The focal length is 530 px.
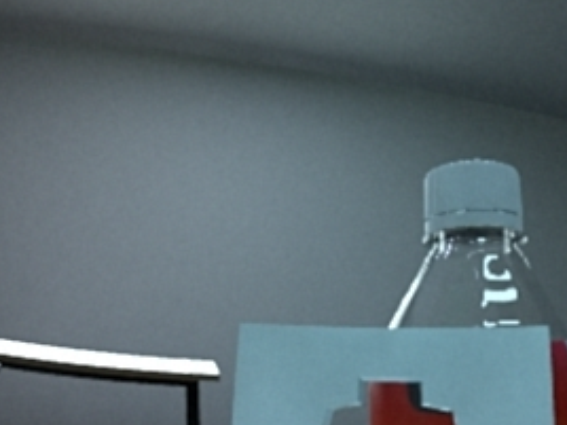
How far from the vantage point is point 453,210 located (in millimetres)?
148

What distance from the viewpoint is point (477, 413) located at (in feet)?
0.162

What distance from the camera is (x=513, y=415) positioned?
48mm

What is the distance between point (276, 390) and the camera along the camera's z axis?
56 millimetres

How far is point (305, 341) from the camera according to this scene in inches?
2.26

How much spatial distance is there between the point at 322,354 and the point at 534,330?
0.023 meters

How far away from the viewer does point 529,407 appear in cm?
4.8

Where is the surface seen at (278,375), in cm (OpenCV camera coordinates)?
(-0.1, 1.8, 5.7)

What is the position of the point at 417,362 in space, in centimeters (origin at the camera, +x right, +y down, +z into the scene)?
(1.4, 1.6, 5.3)

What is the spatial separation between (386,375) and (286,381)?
1.1cm

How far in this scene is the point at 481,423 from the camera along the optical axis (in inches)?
1.92

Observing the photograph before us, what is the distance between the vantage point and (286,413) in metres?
0.055

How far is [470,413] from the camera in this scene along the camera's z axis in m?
0.049

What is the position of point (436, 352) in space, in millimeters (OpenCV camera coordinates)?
(16, 15, 53)
